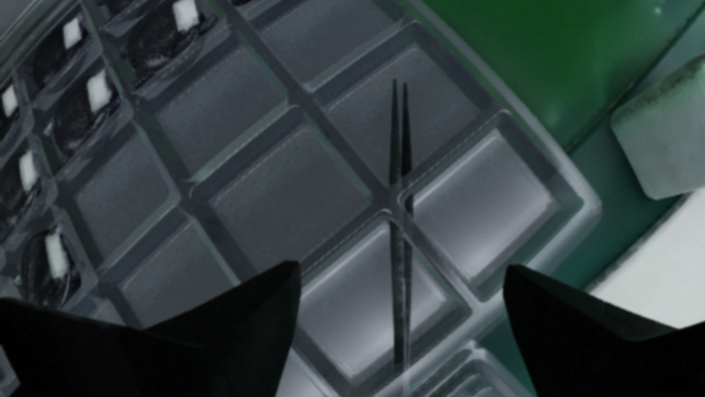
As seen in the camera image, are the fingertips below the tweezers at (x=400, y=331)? Nope.
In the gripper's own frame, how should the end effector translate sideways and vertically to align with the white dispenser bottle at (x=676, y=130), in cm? 12.2cm to the right and 4.3cm up.
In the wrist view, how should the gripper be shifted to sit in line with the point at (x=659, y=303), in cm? 13.2cm to the right and 4.2cm down.
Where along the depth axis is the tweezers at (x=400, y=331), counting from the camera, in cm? 13.6cm.
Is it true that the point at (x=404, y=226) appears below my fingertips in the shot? Nope.
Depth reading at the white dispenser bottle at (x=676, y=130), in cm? 13.6cm.
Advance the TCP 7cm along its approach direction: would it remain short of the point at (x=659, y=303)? Nope.
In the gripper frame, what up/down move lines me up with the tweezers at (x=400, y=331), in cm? 3.2cm down.
